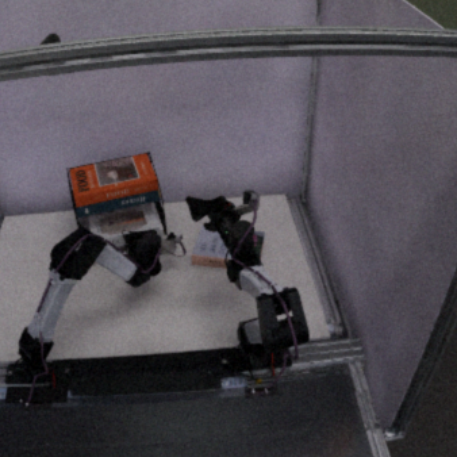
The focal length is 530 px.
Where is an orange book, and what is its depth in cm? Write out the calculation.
Position in the image: (89, 191)
Endpoints: (73, 188), (153, 170)
Size in the image = √((153 − 73)² + (188 − 170)²) = 82 px
Real size ≈ 27.1 cm
Depth = focal length × real size ÷ size in the image = 530 × 27.1 ÷ 82 = 175.2 cm
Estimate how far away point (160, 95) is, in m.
1.767
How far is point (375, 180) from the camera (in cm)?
127.8
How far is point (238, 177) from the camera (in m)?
2.021
